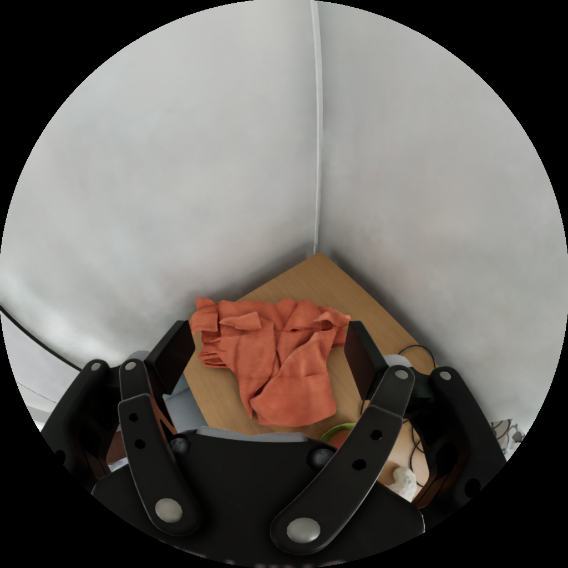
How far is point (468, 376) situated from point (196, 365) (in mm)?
667

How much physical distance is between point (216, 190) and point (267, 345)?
12.20 inches

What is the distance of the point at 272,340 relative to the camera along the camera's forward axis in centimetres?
31.6

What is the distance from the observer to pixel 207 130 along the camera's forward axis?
24.8 cm

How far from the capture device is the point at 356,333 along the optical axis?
0.285 ft

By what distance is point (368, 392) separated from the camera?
0.223ft

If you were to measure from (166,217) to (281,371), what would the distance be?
36.4 centimetres

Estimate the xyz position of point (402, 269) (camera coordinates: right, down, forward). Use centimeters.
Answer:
(27.0, -3.2, 39.1)

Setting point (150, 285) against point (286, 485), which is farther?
point (150, 285)

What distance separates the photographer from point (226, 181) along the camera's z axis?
1.128 ft

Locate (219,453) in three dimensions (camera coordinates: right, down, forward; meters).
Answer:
(-0.016, 0.042, 0.034)

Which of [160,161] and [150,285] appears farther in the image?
[150,285]

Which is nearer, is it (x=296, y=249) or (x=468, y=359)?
(x=468, y=359)

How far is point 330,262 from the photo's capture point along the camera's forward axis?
0.536m

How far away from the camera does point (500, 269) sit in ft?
0.582

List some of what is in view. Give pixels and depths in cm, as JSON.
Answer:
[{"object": "orange cloth", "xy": [295, 346], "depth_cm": 31.1}]

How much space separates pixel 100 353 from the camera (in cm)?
39.7

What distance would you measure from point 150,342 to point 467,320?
848 millimetres
